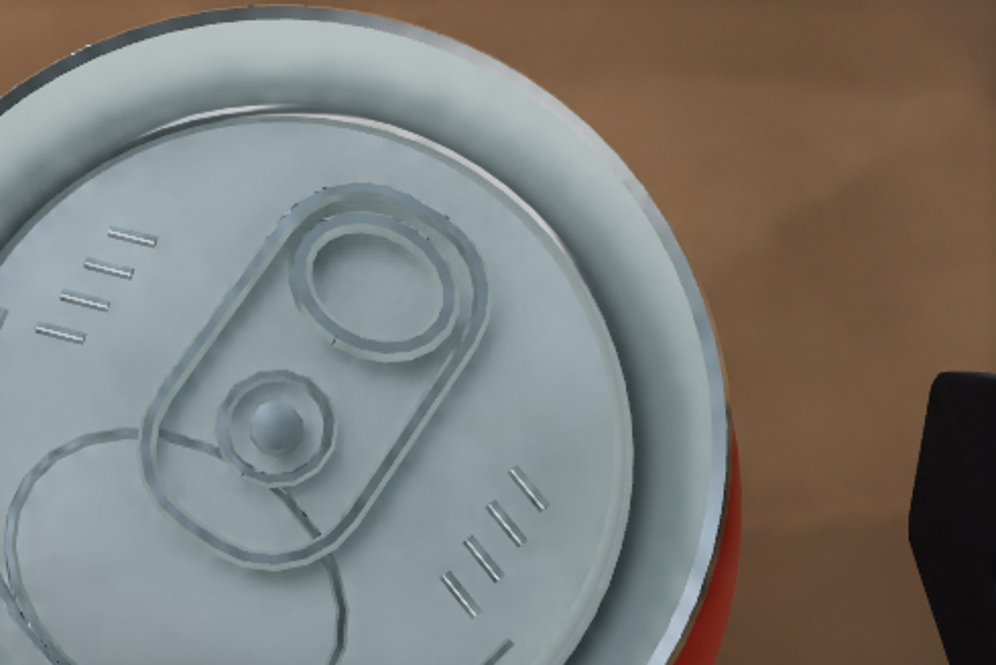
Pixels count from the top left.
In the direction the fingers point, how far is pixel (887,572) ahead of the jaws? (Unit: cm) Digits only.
7.5
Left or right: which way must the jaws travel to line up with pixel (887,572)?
right
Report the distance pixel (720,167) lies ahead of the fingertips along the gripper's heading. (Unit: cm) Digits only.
11.4
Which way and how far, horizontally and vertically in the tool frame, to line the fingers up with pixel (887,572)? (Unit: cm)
7.5 right, 5.6 down
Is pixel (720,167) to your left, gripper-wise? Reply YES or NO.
NO
